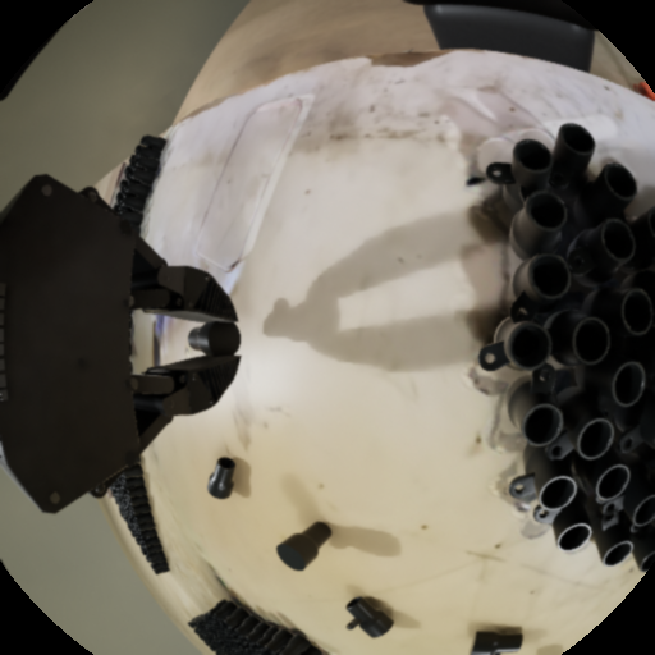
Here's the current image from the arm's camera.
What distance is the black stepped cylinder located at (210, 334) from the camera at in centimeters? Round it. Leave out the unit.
17

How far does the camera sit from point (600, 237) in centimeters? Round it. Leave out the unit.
6

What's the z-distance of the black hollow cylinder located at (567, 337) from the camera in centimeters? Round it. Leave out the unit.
8

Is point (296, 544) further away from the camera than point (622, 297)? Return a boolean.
true

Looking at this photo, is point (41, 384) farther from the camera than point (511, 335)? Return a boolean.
false

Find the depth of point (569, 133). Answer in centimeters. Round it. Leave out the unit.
7

